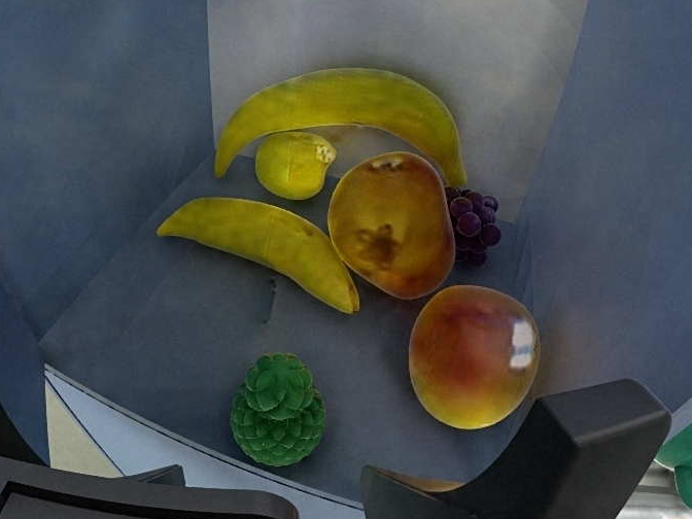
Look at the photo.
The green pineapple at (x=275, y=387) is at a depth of 15.4 cm.
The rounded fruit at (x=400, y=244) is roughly 6.7 cm across.
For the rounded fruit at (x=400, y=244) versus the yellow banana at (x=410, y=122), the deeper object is the yellow banana.
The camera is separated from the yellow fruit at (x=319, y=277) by 24.4 cm.
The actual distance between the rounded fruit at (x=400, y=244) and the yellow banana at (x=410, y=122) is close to 9.0 cm.
